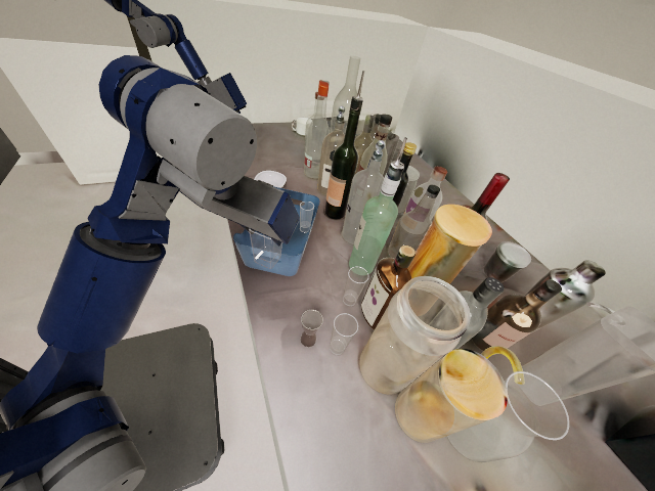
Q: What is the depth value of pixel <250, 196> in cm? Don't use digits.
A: Thirty-two centimetres
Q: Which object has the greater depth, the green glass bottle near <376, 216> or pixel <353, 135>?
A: Pixel <353, 135>
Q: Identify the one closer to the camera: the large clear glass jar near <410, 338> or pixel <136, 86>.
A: Pixel <136, 86>
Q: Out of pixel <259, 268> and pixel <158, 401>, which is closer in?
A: Pixel <259, 268>
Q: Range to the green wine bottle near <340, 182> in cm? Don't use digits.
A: Seventy-five centimetres
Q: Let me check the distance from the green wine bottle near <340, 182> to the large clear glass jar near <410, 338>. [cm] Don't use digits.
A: Fifty centimetres
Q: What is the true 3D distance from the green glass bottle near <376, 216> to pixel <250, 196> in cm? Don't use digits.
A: Thirty-one centimetres
